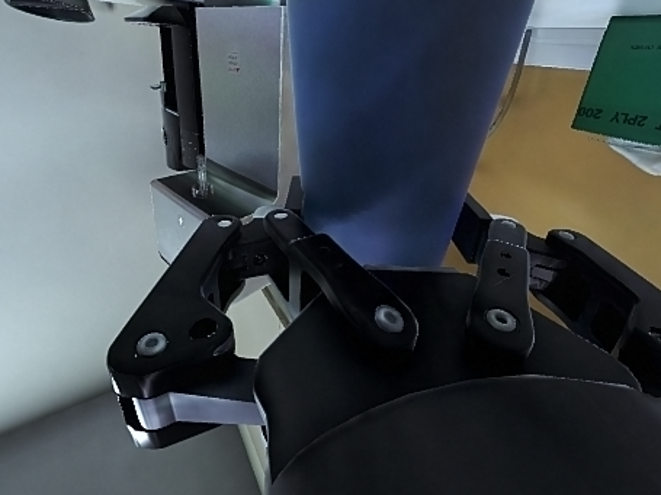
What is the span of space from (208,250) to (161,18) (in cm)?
59.9

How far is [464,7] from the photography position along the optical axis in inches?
2.90

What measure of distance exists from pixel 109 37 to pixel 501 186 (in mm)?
1323

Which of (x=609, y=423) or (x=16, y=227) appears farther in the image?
(x=16, y=227)

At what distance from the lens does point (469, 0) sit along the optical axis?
7.3 centimetres

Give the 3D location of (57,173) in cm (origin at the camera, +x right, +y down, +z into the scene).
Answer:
(-100.5, -29.4, 117.8)

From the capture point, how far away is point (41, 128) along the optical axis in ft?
3.525

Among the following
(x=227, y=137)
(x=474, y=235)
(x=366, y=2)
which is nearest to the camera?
(x=366, y=2)

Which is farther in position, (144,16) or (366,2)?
(144,16)

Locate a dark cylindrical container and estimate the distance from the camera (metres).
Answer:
(23, 2), 0.667 metres

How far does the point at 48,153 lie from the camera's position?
3.699ft

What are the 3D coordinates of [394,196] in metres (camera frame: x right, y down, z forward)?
(0.022, -0.020, 0.111)

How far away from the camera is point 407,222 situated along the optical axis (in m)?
0.118

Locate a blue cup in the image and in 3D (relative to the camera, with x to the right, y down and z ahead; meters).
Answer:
(442,70), at (0.032, -0.051, 0.083)

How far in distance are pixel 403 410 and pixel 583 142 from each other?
0.583 metres

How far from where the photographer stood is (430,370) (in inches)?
2.95

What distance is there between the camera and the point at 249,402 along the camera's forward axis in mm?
75

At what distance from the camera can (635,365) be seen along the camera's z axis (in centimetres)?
8.5

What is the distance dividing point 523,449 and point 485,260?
6.6 centimetres
